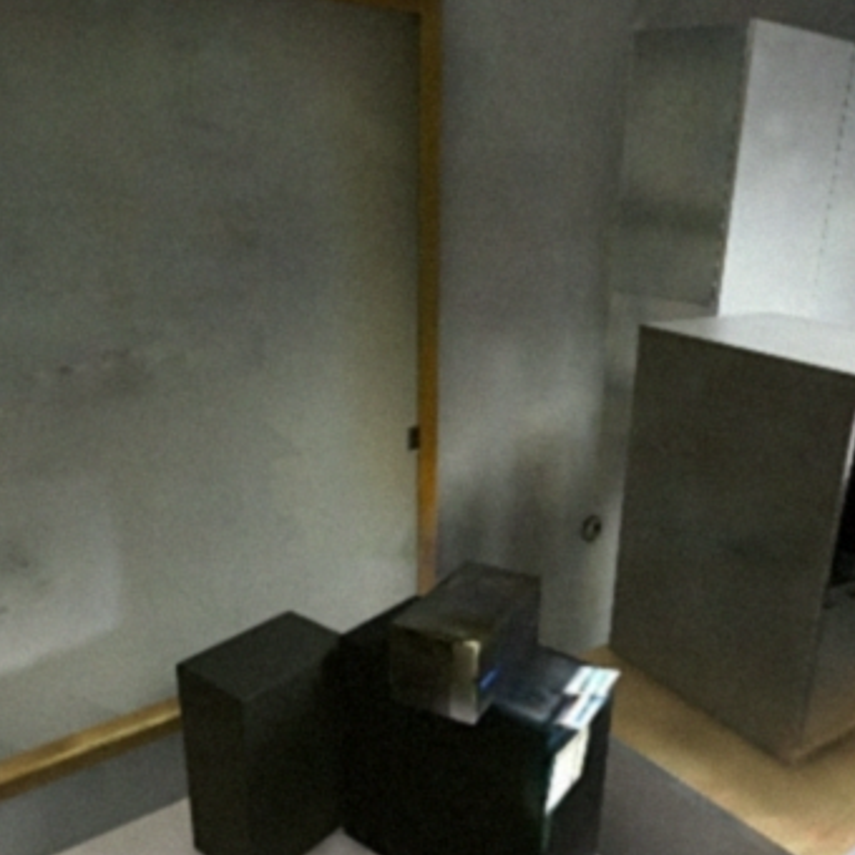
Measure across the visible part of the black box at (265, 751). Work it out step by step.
Actual span: about 24.8 cm
Edge pixels: (183, 753), (341, 750)
Span in the image = sqrt((341 - 183)^2 + (753 - 750)^2) = 158 px
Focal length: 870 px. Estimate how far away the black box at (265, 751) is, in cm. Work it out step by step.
Distance from the camera = focal length * actual span / span in the image = 870 * 24.8 / 158 = 136.6 cm
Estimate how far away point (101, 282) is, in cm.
126.5
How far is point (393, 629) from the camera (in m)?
1.174
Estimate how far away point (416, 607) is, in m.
1.216
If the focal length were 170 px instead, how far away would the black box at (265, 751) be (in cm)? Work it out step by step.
Distance from the camera = focal length * actual span / span in the image = 170 * 24.8 / 158 = 26.7 cm
